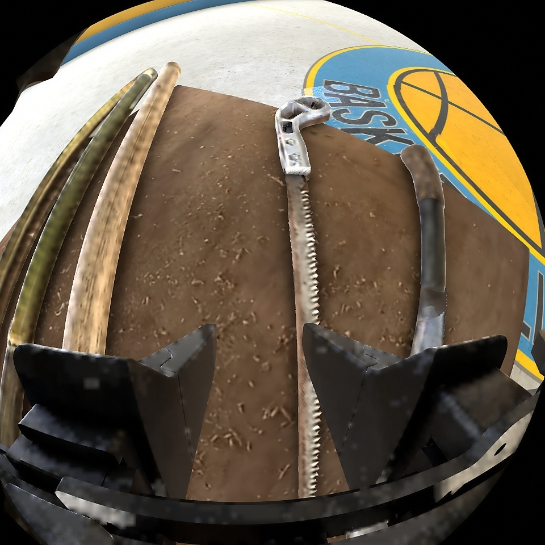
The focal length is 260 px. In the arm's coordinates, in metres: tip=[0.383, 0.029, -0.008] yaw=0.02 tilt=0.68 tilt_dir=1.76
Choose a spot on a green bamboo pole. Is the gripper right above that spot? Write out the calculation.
Green bamboo pole: pixel (26, 296)
Spot straight below the gripper: (265, 354)
Error right in the image ≈ -0.210 m
Error up in the image ≈ 0.035 m
Image right, in the arm's axes = (cos(yaw), sin(yaw)) = (cos(0.02), sin(0.02)) = (1.000, 0.020)
Image up, in the arm's axes = (-sin(yaw), cos(yaw)) = (-0.020, 1.000)
Move = error right × image right + error up × image up = -0.210 × (1.000, 0.020) + 0.035 × (-0.020, 1.000) = (-0.211, 0.031) m
Goal = tip + move = (0.383, 0.029) + (-0.211, 0.031) = (0.172, 0.060) m
Length of the move = √((-0.211)² + 0.031²) = 0.213 m
Lined up (within 0.02 m)? 0.213 ≥ 0.02, so no
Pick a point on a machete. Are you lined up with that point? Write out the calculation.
Machete: pixel (434, 256)
Spot straight below the gripper: (265, 354)
Error right in the image ≈ 0.133 m
Error up in the image ≈ 0.057 m
Image right, in the arm's axes = (cos(yaw), sin(yaw)) = (cos(0.02), sin(0.02)) = (1.000, 0.020)
Image up, in the arm's axes = (-sin(yaw), cos(yaw)) = (-0.020, 1.000)
Move = error right × image right + error up × image up = 0.133 × (1.000, 0.020) + 0.057 × (-0.020, 1.000) = (0.132, 0.060) m
Goal = tip + move = (0.383, 0.029) + (0.132, 0.060) = (0.515, 0.089) m
Length of the move = √(0.132² + 0.060²) = 0.145 m
Lined up (within 0.02 m)? 0.145 ≥ 0.02, so no
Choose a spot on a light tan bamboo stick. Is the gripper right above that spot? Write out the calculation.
Light tan bamboo stick: pixel (79, 334)
Spot straight below the gripper: (265, 354)
Error right in the image ≈ -0.122 m
Error up in the image ≈ 0.003 m
Image right, in the arm's axes = (cos(yaw), sin(yaw)) = (cos(0.02), sin(0.02)) = (1.000, 0.020)
Image up, in the arm's axes = (-sin(yaw), cos(yaw)) = (-0.020, 1.000)
Move = error right × image right + error up × image up = -0.122 × (1.000, 0.020) + 0.003 × (-0.020, 1.000) = (-0.122, 0.001) m
Goal = tip + move = (0.383, 0.029) + (-0.122, 0.001) = (0.261, 0.030) m
Length of the move = √((-0.122)² + 0.001²) = 0.122 m
Lined up (within 0.02 m)? 0.122 ≥ 0.02, so no
